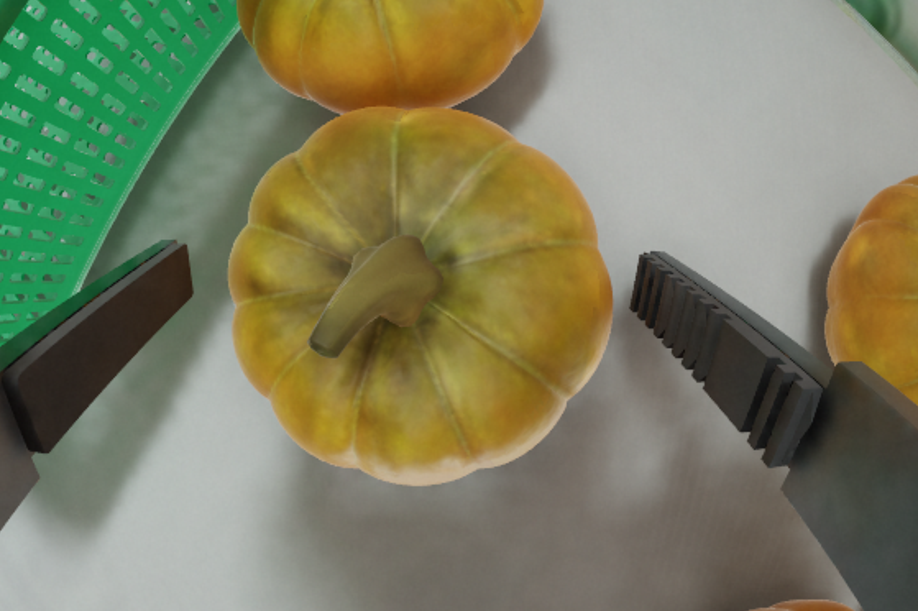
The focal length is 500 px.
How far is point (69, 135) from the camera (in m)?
0.10
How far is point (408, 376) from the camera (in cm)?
8.2
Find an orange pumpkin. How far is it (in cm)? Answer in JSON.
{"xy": [455, 353], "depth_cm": 8.0}
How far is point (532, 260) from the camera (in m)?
0.08
